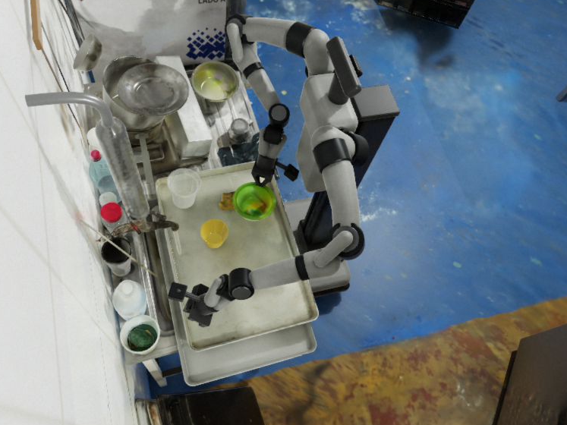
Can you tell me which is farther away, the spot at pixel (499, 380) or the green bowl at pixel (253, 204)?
The spot at pixel (499, 380)

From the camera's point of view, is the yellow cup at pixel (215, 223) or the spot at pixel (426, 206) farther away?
The spot at pixel (426, 206)

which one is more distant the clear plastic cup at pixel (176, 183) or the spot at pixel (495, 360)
The spot at pixel (495, 360)

